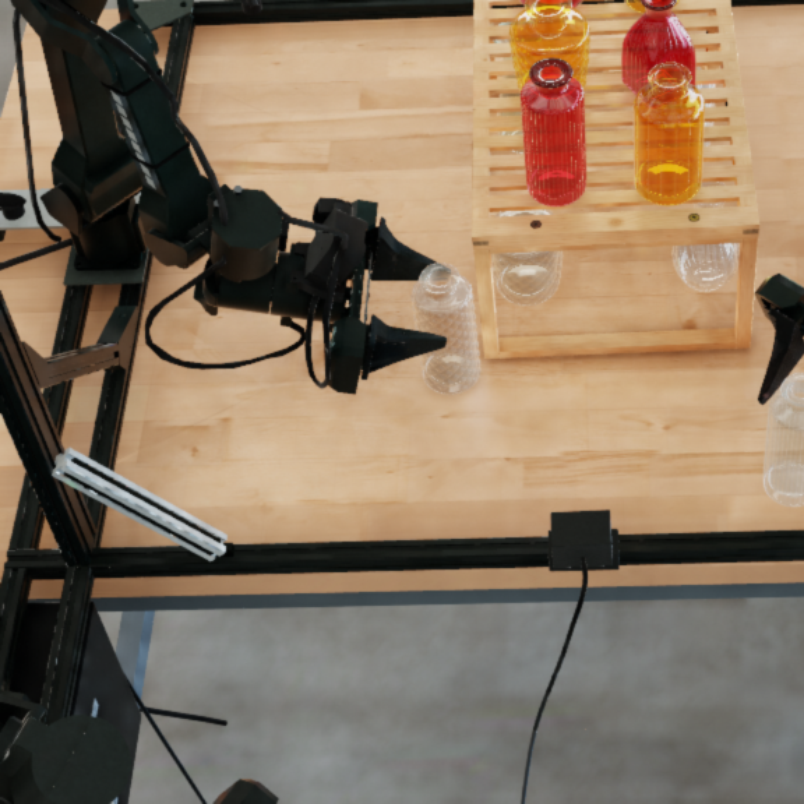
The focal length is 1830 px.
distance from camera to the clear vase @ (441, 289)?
1.60 m

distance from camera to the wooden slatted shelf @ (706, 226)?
1.58 m

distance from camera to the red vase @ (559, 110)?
1.52 m

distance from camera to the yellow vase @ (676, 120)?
1.52 m

